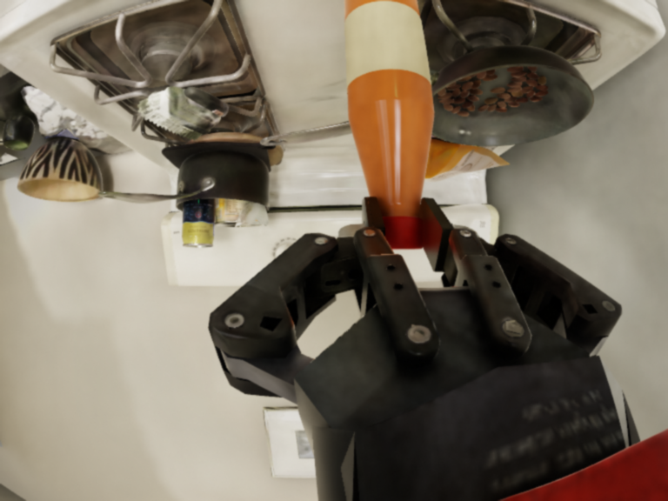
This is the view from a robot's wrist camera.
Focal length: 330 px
The distance between the lens and the grate at (62, 70) is 22.5 cm.
The spot at pixel (241, 122) lies at roughly 53.4 cm from the camera.
From the lens, the striped bowl at (55, 177) is about 66.4 cm away.
The distance from the camera to the sauce bottle at (385, 98) is 14.7 cm.
Out of the black pot at (194, 175) and the spot at pixel (90, 183), closest to the camera is the black pot at (194, 175).
Between the spot at pixel (403, 106) and the spot at pixel (278, 452), the one lying at greater depth is the spot at pixel (278, 452).
